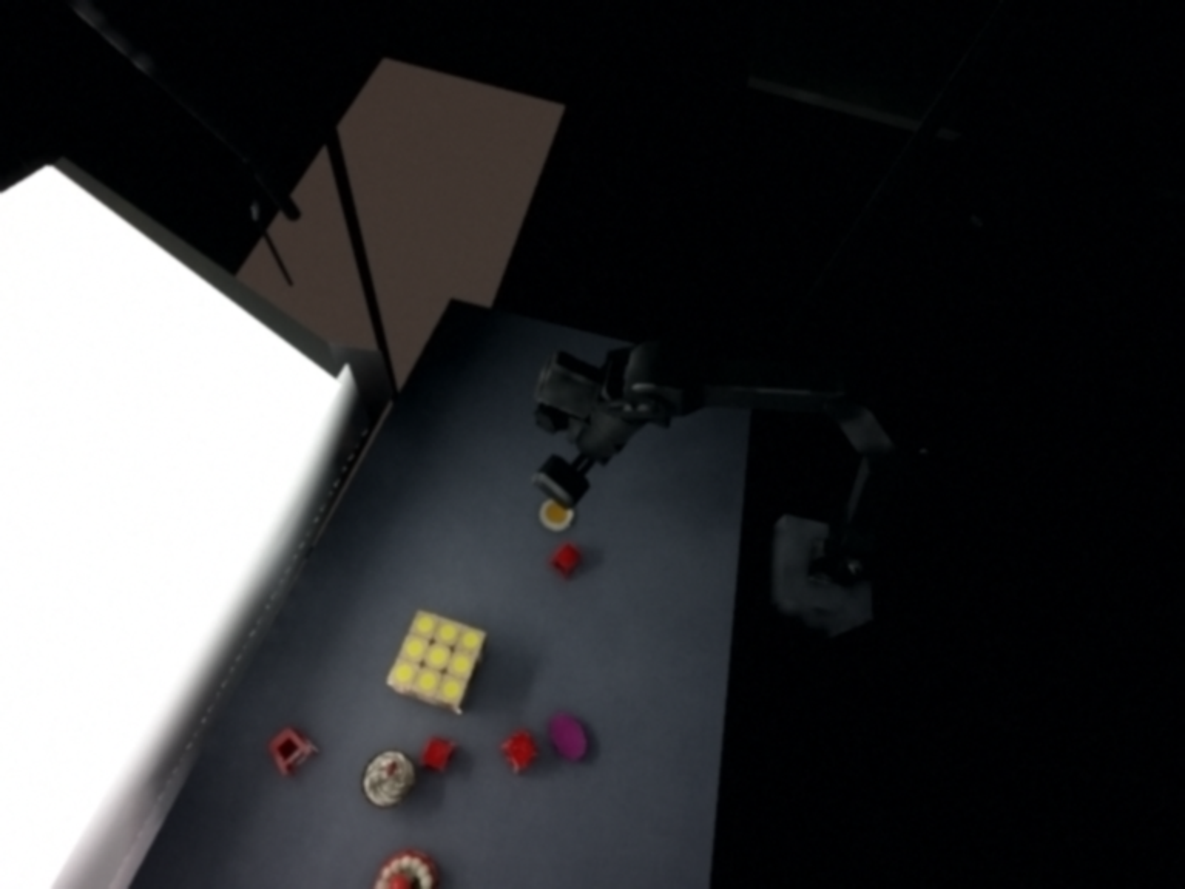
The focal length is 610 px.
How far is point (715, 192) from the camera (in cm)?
230.7
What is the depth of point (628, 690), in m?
0.81
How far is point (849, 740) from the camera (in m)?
1.54
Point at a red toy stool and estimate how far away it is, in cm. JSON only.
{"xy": [286, 743], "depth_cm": 71.7}
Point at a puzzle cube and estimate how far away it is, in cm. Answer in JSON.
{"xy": [452, 661], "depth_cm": 71.2}
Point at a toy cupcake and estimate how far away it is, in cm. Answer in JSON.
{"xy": [391, 775], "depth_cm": 66.9}
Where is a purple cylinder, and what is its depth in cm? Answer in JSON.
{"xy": [565, 730], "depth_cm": 75.7}
